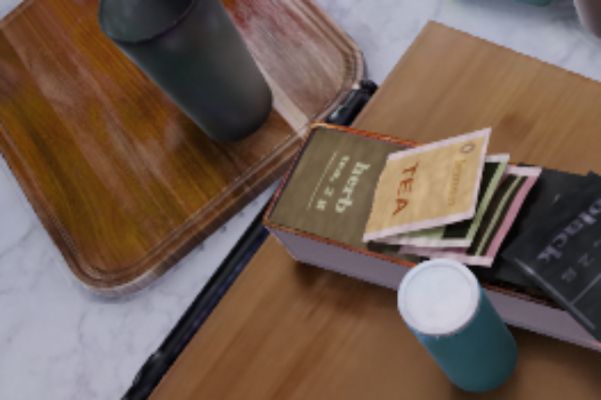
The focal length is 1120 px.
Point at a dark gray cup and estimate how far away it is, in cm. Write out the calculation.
Pixel: (174, 53)
Endpoints: (155, 83), (227, 11)
Span in pixels = sqrt((227 - 155)^2 + (83 - 11)^2) = 102 px
Real span ≈ 7.9 cm
Distance = focal length * real span / span in pixels = 1120 * 7.9 / 102 = 86.7 cm
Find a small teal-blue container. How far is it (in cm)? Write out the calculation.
Pixel: (487, 362)
Endpoints: (437, 363), (503, 322)
Span in pixels = sqrt((503 - 437)^2 + (363 - 322)^2) = 78 px
Real span ≈ 4.2 cm
Distance = focal length * real span / span in pixels = 1120 * 4.2 / 78 = 60.3 cm
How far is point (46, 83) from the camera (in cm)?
110.5
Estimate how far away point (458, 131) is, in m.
0.74
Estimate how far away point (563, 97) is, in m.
0.71
